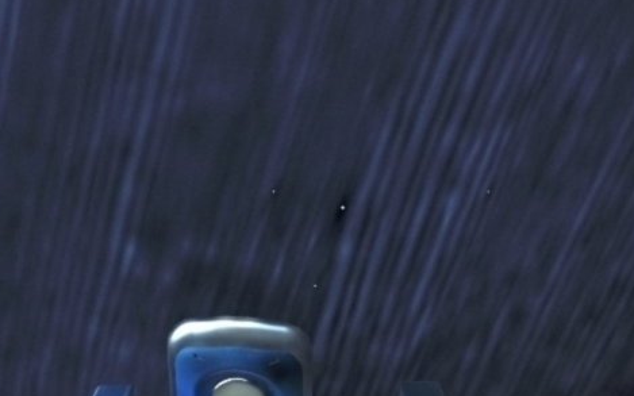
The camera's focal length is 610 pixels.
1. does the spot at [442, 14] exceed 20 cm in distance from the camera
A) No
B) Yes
A
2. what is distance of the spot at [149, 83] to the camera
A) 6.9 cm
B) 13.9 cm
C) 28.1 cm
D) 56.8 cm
B
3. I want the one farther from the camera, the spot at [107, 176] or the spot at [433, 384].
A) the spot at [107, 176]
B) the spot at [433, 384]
A
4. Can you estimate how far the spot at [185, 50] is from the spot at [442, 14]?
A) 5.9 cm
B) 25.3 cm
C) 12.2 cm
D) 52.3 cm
A
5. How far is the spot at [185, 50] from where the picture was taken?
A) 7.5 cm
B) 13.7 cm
B
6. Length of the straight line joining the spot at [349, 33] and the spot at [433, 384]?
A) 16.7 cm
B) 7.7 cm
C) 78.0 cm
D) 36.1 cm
B
